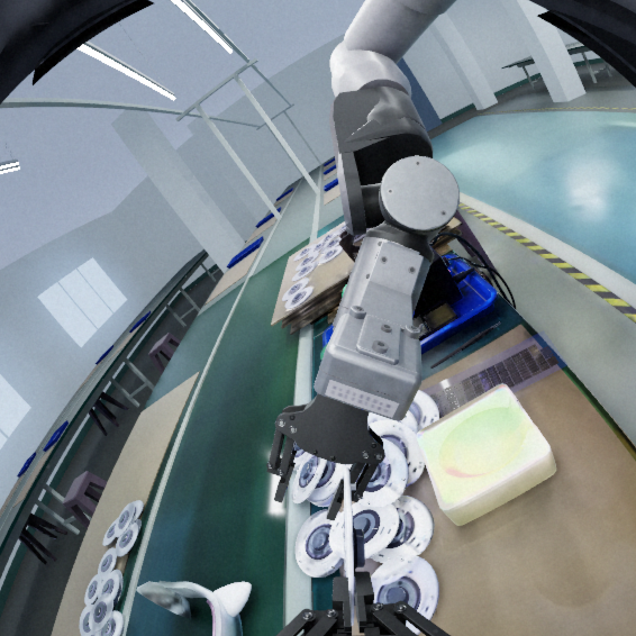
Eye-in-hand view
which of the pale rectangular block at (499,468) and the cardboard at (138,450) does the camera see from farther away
The cardboard.
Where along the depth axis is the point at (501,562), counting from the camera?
25.9 cm.
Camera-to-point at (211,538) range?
53.7 cm.
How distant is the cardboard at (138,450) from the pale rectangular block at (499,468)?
107.8 cm.
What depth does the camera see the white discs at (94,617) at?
47.6 cm.
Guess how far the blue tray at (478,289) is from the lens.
61.4 cm.
